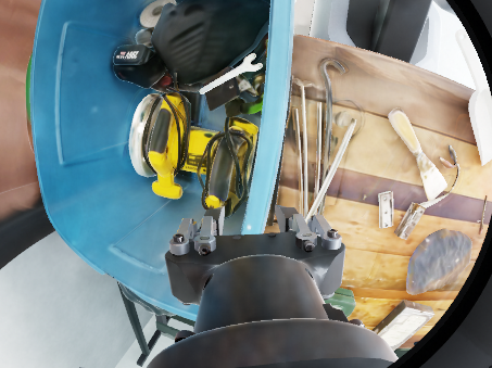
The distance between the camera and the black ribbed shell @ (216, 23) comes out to 48.2 cm.
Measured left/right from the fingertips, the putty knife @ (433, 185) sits 31.2 cm to the right.
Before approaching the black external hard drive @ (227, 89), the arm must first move 4.3 cm to the left and 18.2 cm up.
